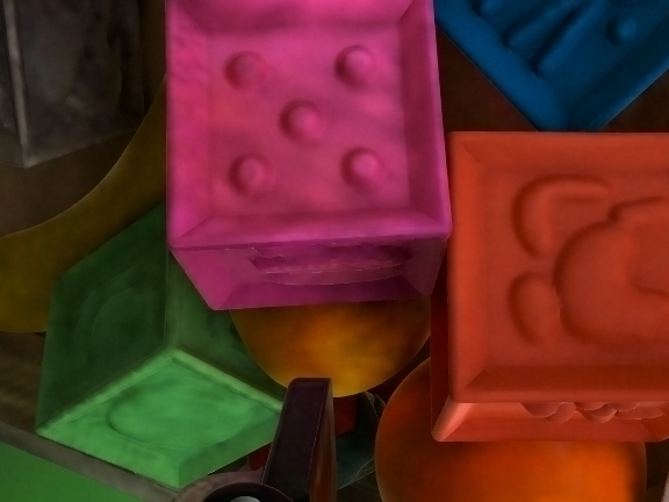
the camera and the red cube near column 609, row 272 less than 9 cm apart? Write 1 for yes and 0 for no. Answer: 0
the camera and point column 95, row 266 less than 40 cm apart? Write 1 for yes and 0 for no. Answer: 1
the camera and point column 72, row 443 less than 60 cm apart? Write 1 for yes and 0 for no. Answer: 1
